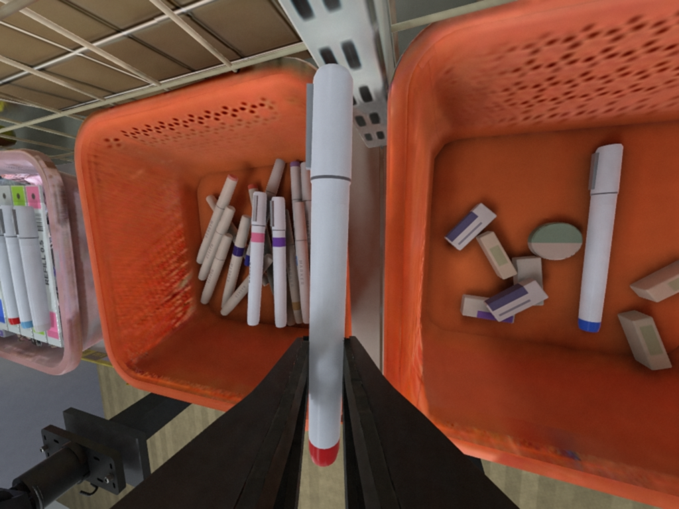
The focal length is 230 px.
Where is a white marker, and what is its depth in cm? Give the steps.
Pixel: (324, 231)
Edges: (325, 466), (330, 203)
Size in the image = sqrt((330 - 325)^2 + (466 - 203)^2) = 263 px
Real size: about 9.7 cm
Depth = focal length * real size / size in the image = 230 * 9.7 / 263 = 8.5 cm
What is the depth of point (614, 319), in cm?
18.9
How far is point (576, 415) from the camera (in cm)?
15.2
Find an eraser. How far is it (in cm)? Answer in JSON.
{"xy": [641, 333], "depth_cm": 17.2}
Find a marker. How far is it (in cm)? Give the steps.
Pixel: (299, 232)
Edges: (298, 202), (307, 323)
Size in the image = sqrt((307 - 298)^2 + (323 - 202)^2) = 121 px
Real size: about 12.7 cm
Depth = focal length * real size / size in the image = 230 * 12.7 / 121 = 24.1 cm
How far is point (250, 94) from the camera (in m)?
0.159
